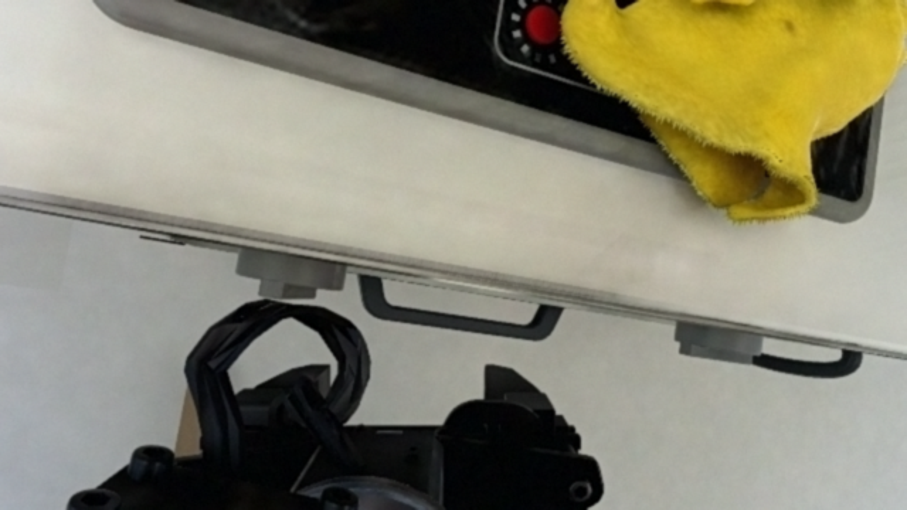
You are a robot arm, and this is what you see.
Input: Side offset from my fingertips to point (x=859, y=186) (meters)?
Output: 0.179m to the right
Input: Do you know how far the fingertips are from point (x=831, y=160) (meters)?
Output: 0.187m
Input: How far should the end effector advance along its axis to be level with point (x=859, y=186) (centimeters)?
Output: 3.3cm
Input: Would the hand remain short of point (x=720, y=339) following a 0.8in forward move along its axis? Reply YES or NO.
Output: YES
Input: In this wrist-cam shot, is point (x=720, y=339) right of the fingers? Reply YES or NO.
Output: YES
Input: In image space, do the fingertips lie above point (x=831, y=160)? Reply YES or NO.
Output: NO
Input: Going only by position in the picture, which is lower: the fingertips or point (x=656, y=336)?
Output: the fingertips
